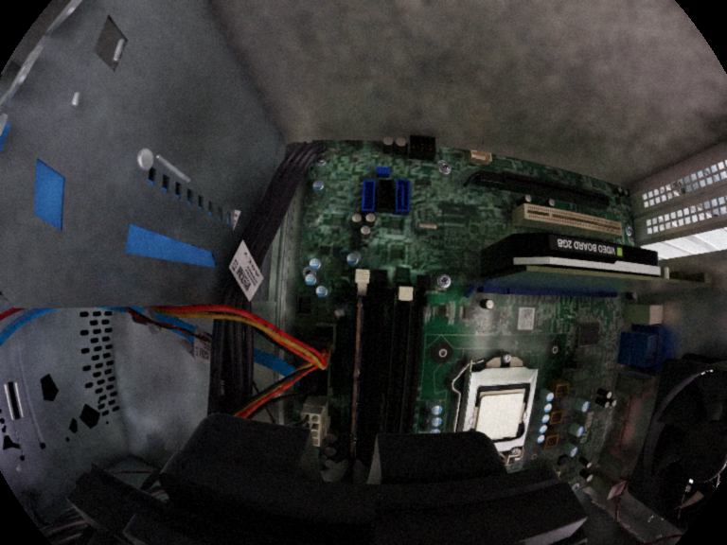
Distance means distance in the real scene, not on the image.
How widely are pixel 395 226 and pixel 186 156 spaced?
0.108 m

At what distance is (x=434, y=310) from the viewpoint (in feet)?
0.486

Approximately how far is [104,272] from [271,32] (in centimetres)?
9.7

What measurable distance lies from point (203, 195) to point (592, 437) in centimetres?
27.4

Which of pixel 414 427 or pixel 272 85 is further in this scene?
pixel 414 427

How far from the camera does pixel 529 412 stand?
0.444 feet

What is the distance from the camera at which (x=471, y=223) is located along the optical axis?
0.150m

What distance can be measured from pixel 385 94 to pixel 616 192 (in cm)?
18.2

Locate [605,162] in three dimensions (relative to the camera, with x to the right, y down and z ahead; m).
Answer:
(0.162, -0.074, 0.132)

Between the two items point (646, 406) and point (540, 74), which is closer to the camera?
point (540, 74)

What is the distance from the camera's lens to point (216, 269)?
0.325 ft

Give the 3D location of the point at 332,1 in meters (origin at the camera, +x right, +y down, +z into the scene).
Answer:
(-0.010, -0.089, 0.063)

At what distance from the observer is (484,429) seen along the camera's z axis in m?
0.135

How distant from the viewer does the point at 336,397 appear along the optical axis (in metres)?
0.146

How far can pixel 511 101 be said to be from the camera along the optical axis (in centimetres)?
10.6

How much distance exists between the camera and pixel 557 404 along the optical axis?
141 mm

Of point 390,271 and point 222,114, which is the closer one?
point 222,114

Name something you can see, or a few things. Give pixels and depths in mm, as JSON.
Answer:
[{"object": "ram module", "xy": [352, 430], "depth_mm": 111}, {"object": "cpu chip", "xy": [496, 415], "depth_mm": 135}, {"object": "cable", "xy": [284, 341], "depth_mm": 109}]
